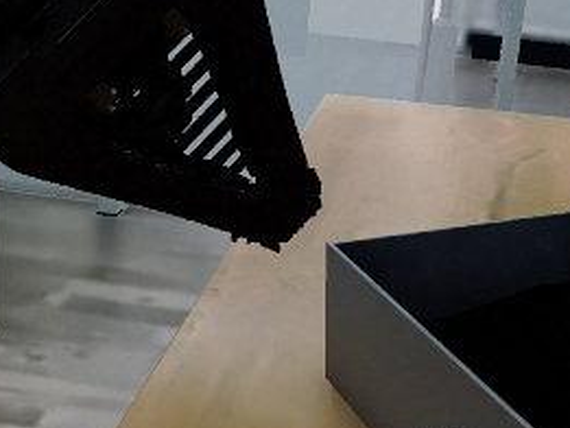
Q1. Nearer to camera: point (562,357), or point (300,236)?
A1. Point (562,357)

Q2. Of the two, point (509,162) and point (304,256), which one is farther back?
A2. Point (509,162)

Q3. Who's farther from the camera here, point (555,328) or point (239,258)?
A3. Point (239,258)

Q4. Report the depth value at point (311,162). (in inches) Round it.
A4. 32 inches

